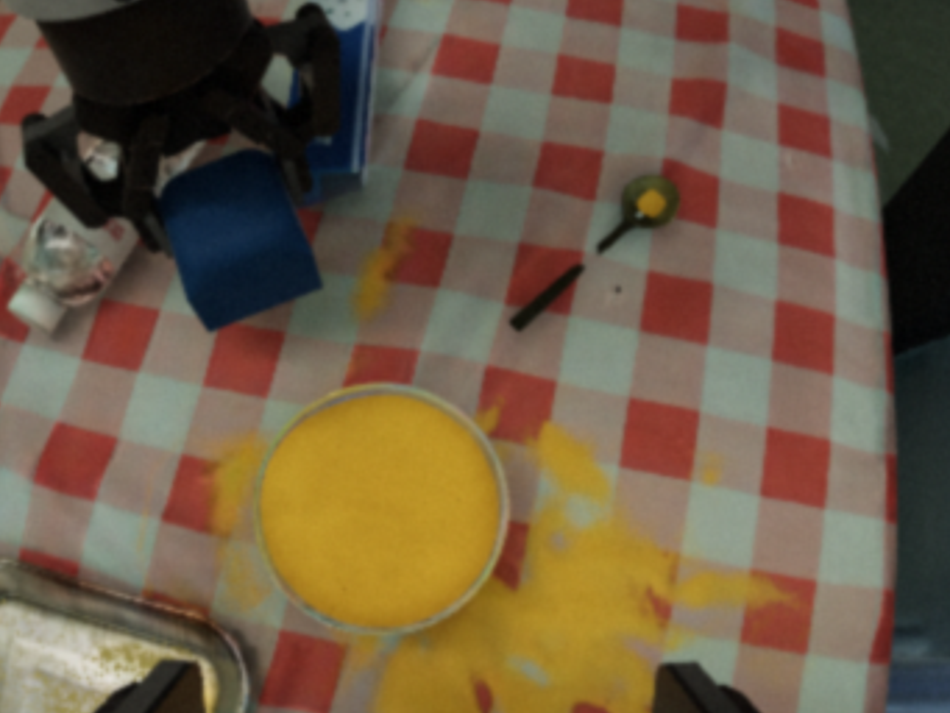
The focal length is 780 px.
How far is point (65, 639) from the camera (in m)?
0.374
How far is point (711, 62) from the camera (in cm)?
47.7
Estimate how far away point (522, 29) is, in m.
0.494
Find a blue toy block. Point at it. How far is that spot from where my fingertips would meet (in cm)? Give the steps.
Where the fingertips would meet: pixel (428, 702), depth ≈ 14.4 cm
Blue toy block: pixel (268, 252), depth ≈ 33.3 cm
Ahead = object depth − fingertip depth = 33.3 − 14.4 = 18.9 cm
Right of the fingertips ≈ -7.2 cm
Down from the fingertips ≈ -12.8 cm
Distance = √(ahead² + right² + down²) = √(18.9² + (-7.2)² + (-12.8)²) = 23.9 cm
